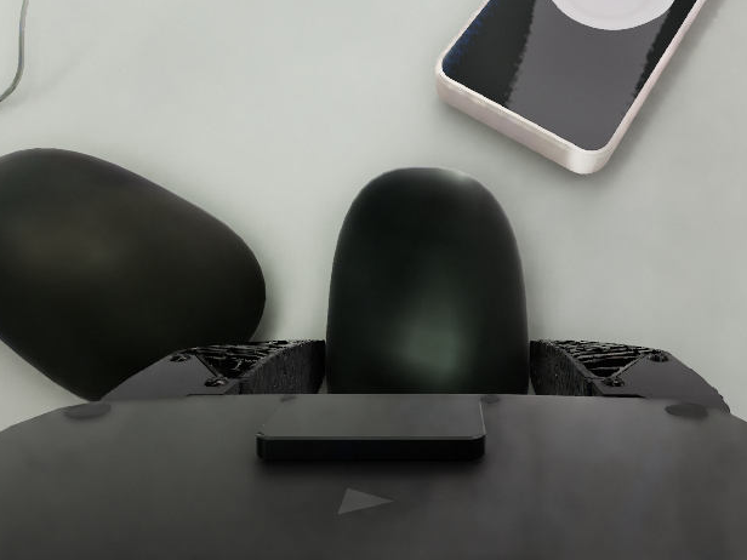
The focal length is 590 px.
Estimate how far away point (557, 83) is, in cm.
22.4
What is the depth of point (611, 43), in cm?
23.1
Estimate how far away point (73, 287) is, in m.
0.179
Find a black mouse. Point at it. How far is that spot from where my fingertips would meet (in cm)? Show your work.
Where the fingertips would meet: at (428, 352), depth ≈ 19.9 cm
Black mouse: at (87, 298), depth ≈ 17.8 cm
Ahead = object depth - fingertip depth = 17.8 - 19.9 = -2.1 cm
Right of the fingertips ≈ -10.2 cm
Down from the fingertips ≈ -2.1 cm
Distance = sqrt(ahead^2 + right^2 + down^2) = sqrt((-2.1)^2 + (-10.2)^2 + (-2.1)^2) = 10.6 cm
